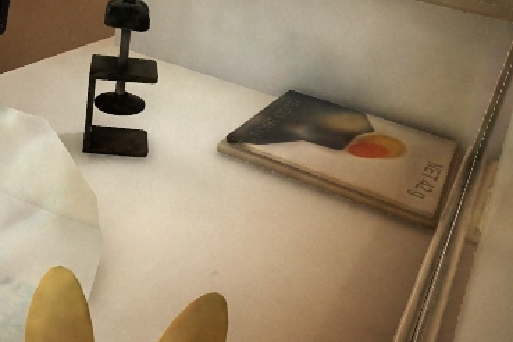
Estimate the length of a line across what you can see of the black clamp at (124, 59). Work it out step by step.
Actual span ≈ 12.8 cm
Opposite edges: (115, 155), (131, 0)
Span in the image = √((131 − 115)² + (155 − 0)²) = 156 px
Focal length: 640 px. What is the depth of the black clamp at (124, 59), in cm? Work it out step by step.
Distance = focal length × actual span / span in the image = 640 × 12.8 / 156 = 52.5 cm
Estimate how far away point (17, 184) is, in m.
0.415
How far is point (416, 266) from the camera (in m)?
0.452
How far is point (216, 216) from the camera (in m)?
0.476
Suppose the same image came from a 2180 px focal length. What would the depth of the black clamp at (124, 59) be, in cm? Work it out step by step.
Distance = focal length × actual span / span in the image = 2180 × 12.8 / 156 = 178.9 cm
